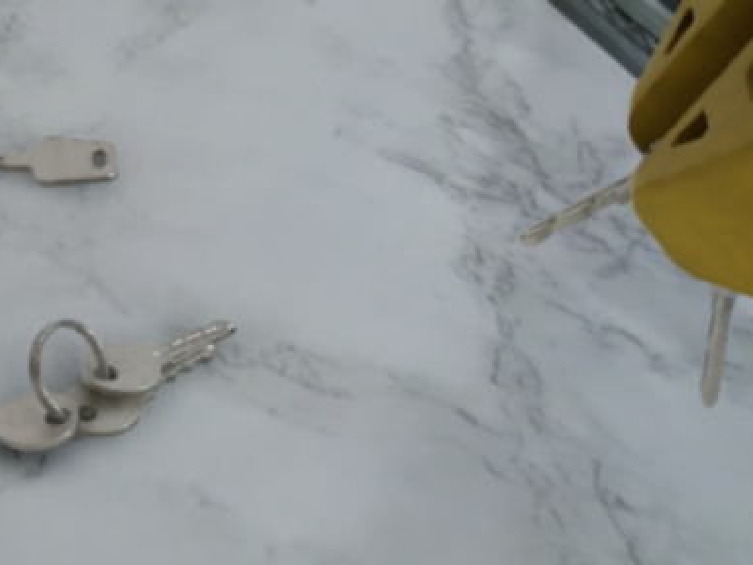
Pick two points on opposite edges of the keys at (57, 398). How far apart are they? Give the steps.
Physical size ≈ 2.3 cm
Opposite edges: (44, 328), (66, 441)
Size in the image = √((66 − 44)² + (441 − 328)²) = 115 px
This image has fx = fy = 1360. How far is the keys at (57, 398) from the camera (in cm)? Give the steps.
Depth = focal length × physical size / size in the image = 1360 × 2.3 / 115 = 27.2 cm
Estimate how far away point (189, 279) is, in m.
0.32
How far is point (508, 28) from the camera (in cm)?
45.7
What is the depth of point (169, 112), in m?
0.39
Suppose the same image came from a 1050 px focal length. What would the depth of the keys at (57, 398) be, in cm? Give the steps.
Depth = focal length × physical size / size in the image = 1050 × 2.3 / 115 = 21.0 cm
